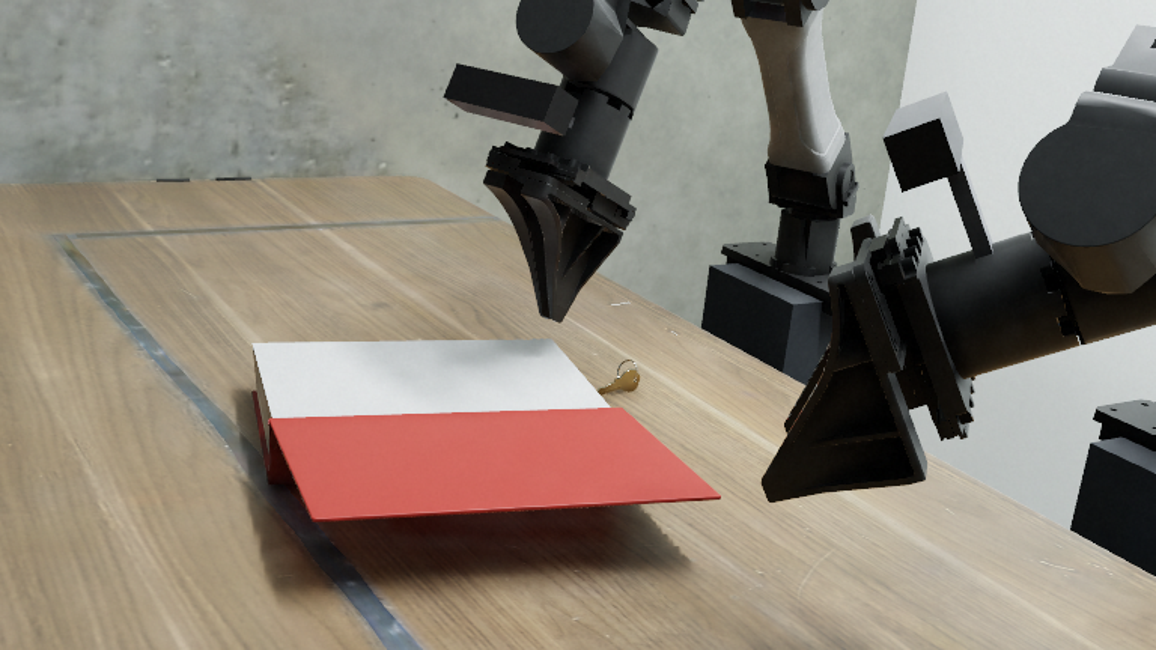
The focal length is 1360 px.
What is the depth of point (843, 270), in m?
0.594
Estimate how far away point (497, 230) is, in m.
1.502
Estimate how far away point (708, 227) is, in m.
2.002
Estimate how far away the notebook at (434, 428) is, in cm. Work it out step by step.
Real size ≈ 24.0 cm
Opposite edges: (259, 433), (639, 423)
Apparent size = √((639 − 259)² + (433 − 423)²) = 380 px
Distance from the camera = focal length × real size / apparent size = 1360 × 24.0 / 380 = 85.9 cm
